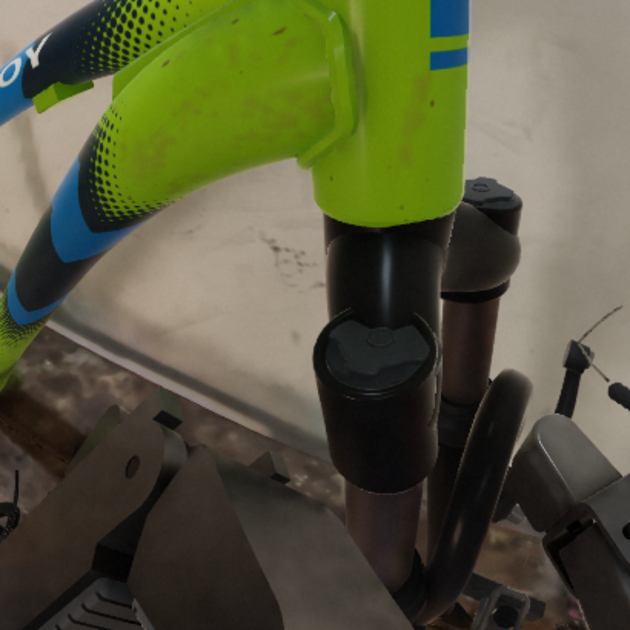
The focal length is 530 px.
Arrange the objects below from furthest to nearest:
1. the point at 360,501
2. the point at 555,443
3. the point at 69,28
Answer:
1. the point at 69,28
2. the point at 360,501
3. the point at 555,443

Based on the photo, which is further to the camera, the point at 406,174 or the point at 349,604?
the point at 406,174

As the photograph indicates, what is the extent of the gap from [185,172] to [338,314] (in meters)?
0.078

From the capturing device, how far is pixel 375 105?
0.435ft

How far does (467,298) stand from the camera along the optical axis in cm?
22.1

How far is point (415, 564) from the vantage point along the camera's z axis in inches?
8.03

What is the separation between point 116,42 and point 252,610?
20.2 cm

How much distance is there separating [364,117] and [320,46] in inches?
0.89

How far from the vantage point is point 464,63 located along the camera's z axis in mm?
134

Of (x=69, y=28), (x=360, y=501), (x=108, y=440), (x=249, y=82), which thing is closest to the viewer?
(x=108, y=440)

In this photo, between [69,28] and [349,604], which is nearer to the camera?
[349,604]

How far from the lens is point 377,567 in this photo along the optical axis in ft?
0.595

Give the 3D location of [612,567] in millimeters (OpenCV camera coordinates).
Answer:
(63, 55, 93)

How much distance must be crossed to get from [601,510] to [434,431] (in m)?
0.057

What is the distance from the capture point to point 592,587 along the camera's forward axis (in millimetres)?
102

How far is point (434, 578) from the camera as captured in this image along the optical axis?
19.3 centimetres

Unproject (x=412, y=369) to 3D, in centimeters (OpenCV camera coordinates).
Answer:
(2.5, 1.4, 13.2)

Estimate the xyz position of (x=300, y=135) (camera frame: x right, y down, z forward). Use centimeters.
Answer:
(-0.5, -5.2, 14.9)

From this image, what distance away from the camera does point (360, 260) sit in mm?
155

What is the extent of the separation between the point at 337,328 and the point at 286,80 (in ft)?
0.227

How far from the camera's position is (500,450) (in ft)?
0.583

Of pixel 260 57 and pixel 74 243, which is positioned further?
pixel 74 243

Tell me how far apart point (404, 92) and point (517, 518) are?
0.273 m
